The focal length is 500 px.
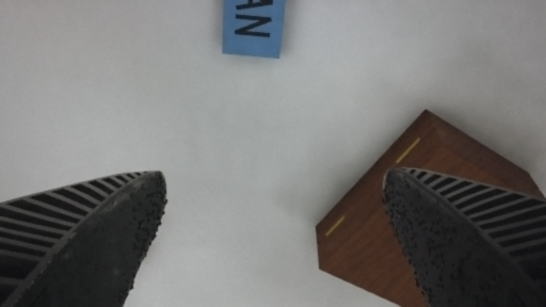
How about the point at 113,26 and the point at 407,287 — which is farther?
the point at 407,287

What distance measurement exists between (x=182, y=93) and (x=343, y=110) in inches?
2.64

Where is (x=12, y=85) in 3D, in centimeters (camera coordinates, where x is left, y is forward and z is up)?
(10.6, 20.4, 2.8)

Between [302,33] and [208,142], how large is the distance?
0.209 ft

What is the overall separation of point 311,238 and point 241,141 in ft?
0.222

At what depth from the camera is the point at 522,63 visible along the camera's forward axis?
0.643 ft

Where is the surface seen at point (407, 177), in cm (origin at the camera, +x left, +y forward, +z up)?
(-3.1, 11.4, -0.5)

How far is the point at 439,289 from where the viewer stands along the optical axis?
96 millimetres

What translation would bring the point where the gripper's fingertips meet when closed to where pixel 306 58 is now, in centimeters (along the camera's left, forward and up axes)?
(-1.3, 5.7, 4.4)

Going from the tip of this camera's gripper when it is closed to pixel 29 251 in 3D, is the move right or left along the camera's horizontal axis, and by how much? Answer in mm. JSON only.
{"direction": "left", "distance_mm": 38}

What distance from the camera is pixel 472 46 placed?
19.2cm

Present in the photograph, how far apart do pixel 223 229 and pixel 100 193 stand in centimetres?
15.0

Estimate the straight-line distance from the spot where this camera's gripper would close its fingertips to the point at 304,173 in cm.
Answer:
9.1

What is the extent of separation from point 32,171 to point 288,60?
0.129 meters

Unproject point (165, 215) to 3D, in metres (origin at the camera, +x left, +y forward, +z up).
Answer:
(0.052, 0.244, -0.031)

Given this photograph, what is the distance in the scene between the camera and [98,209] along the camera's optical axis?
0.306 feet

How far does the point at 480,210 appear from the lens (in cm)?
9.6

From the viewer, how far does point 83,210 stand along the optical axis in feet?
0.306

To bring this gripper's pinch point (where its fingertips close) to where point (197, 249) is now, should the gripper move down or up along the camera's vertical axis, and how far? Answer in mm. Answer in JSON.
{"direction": "down", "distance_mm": 43}

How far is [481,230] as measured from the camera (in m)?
0.084

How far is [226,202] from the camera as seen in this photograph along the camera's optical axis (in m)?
0.239

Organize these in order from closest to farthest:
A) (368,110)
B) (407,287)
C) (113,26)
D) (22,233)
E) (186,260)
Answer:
(22,233) < (113,26) < (368,110) < (407,287) < (186,260)

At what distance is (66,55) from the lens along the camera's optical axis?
0.196 metres

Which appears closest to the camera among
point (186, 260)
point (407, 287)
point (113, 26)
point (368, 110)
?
point (113, 26)

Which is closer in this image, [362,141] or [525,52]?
[525,52]

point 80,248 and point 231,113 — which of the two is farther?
point 231,113

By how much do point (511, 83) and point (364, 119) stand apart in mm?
60
